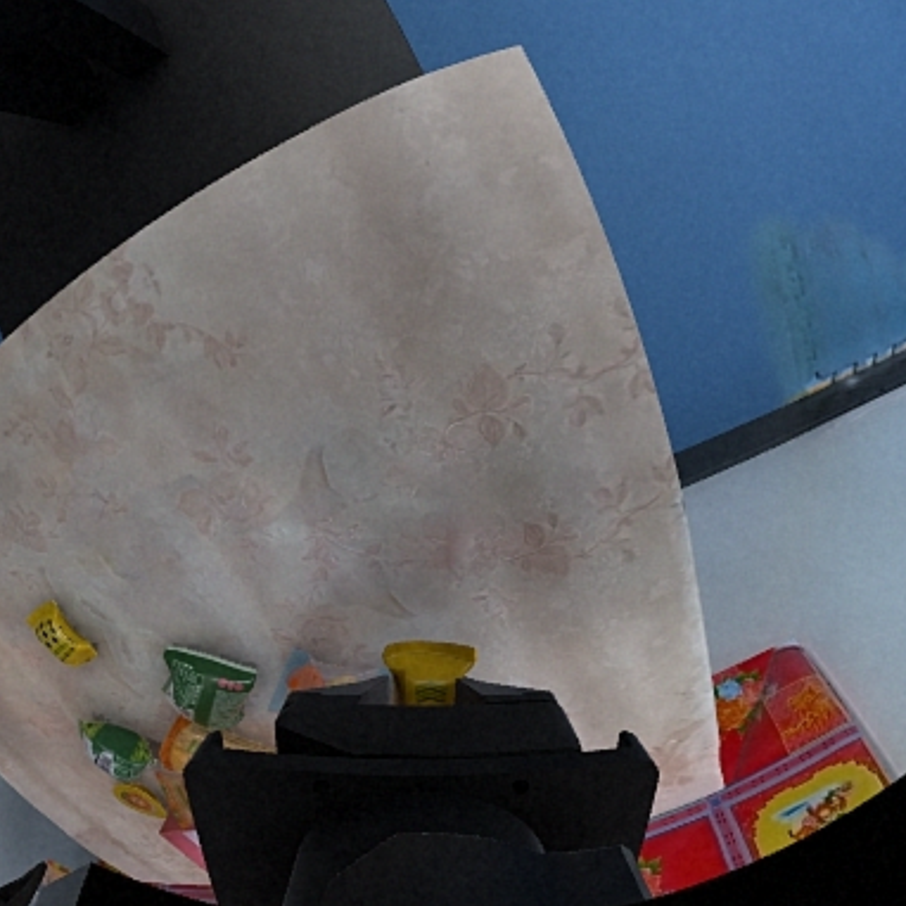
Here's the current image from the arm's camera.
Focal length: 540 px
In the left-right direction, how far is the yellow wrapped candy at x=41, y=622 from the fingers?
Answer:
Close to 9.4 inches to the left.
Would the gripper still be short of the yellow wrapped candy at x=41, y=622 after advancing 7 inches in the direction it points?
Answer:
No.
how much to nudge the hand left or right for the green snack packet at x=198, y=679
Answer:
Should be 4.9 inches to the left.
To aim at the green snack packet at x=198, y=679, must I shift up or down in what my camera sees?
Answer:
Down from the camera's view.
